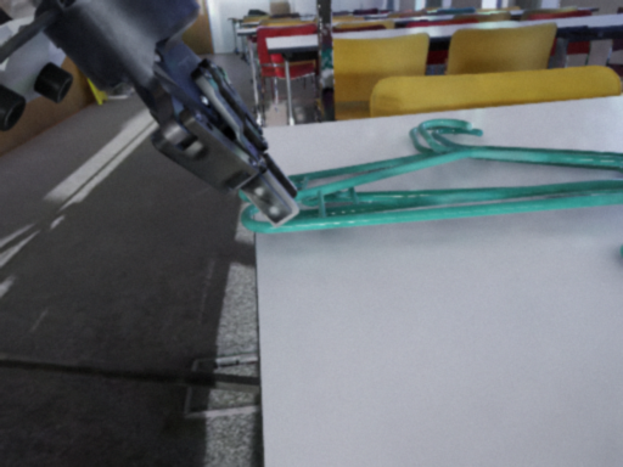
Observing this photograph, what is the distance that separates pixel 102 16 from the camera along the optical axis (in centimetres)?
21.3

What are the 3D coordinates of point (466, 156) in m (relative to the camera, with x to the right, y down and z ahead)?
(0.147, -0.073, 0.422)

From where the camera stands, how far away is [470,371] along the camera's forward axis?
21.1cm

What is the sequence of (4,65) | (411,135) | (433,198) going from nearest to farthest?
1. (4,65)
2. (433,198)
3. (411,135)

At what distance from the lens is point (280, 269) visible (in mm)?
303

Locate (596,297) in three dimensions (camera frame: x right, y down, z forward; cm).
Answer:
(16.4, 3.7, 25.5)

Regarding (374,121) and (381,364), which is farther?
(374,121)

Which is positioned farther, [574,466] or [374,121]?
[374,121]

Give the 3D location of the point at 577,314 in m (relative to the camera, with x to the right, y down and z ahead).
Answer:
(0.145, 0.044, 0.243)

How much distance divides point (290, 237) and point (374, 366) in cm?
14.8

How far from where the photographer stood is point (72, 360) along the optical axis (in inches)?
42.92

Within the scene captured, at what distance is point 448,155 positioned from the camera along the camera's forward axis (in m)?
0.41

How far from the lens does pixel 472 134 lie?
0.54 metres

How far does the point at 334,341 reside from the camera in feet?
0.77

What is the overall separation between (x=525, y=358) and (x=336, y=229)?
0.563 ft

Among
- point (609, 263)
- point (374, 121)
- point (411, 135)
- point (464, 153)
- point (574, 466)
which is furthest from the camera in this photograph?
point (374, 121)

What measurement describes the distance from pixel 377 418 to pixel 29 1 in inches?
10.26

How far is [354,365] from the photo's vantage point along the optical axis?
0.717ft

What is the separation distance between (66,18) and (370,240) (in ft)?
0.75

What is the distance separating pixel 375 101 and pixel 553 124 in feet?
1.15

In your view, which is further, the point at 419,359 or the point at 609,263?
the point at 609,263

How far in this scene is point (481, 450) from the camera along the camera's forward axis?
0.570ft
